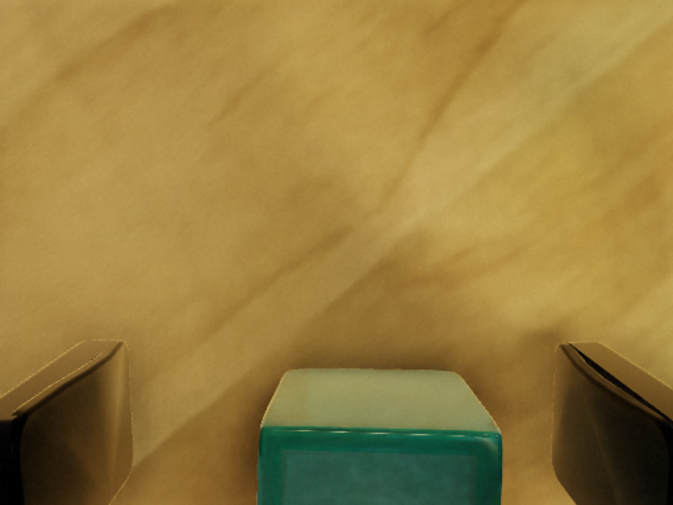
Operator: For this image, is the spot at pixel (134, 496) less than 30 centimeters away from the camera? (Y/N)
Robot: Y
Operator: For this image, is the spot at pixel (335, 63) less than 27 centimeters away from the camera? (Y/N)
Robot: Y
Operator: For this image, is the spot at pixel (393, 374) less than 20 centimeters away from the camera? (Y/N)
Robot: Y
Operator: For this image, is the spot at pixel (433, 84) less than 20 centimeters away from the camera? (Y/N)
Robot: Y
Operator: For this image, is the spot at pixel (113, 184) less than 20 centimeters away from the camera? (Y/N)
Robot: Y
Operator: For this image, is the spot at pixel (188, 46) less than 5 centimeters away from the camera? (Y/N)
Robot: N
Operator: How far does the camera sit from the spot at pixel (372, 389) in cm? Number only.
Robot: 11.3
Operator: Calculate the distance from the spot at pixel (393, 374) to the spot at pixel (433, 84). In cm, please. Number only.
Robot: 5.2
